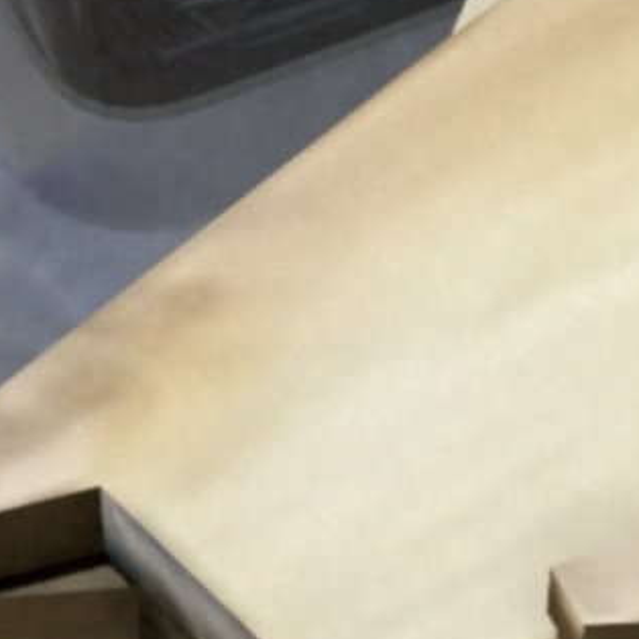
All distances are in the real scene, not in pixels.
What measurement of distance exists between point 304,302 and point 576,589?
0.199 feet

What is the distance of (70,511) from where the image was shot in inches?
17.18

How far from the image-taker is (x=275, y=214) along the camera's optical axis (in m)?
0.457

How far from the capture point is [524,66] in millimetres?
470

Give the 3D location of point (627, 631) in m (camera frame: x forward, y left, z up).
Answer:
(0.401, -0.029, -0.030)

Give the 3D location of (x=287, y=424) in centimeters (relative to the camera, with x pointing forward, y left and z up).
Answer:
(43.9, 0.3, -1.1)

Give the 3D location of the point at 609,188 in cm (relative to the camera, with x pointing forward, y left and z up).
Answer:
(45.9, -3.1, 1.4)

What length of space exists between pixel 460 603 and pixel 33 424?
1.94 inches

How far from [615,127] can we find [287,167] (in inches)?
1.43

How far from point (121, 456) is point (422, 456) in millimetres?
31

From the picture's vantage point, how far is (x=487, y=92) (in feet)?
1.534

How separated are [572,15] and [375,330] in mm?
50

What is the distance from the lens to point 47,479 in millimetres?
435

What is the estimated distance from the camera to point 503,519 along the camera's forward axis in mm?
432

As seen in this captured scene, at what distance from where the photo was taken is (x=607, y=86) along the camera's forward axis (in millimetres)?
468

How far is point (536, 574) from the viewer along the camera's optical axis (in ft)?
1.404

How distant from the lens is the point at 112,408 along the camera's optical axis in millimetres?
441

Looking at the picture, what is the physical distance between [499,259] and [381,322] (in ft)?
0.050
